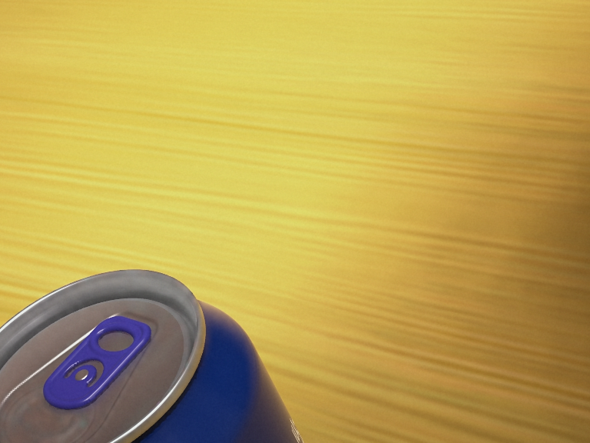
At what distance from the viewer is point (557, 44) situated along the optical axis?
492 millimetres

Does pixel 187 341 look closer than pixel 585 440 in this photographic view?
Yes

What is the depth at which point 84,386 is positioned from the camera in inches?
9.69

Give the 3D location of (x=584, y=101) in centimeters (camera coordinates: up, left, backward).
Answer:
(4.4, -10.8, -45.6)

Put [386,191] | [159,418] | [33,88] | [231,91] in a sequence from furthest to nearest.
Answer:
1. [33,88]
2. [231,91]
3. [386,191]
4. [159,418]

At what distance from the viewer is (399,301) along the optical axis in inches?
16.04

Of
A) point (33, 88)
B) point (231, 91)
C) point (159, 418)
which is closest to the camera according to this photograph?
point (159, 418)

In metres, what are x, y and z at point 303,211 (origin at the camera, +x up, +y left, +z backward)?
(0.004, -0.003, -0.464)

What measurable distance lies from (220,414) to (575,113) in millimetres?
257

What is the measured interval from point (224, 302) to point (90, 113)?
180mm

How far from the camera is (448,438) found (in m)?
0.35

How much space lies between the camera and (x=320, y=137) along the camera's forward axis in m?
0.50

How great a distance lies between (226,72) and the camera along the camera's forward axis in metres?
0.57

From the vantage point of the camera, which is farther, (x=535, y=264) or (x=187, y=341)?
(x=535, y=264)

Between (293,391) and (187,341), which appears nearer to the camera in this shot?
(187,341)

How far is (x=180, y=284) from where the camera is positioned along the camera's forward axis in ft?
0.84

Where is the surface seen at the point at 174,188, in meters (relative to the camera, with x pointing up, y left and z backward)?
(0.014, 0.050, -0.509)

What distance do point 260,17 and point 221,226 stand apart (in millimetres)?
161

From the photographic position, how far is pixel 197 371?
0.783 ft

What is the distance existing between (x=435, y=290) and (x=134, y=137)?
19.8cm

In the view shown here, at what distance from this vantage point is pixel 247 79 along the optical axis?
0.56m

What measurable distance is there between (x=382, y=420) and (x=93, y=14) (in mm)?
372

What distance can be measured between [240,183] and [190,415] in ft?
0.87
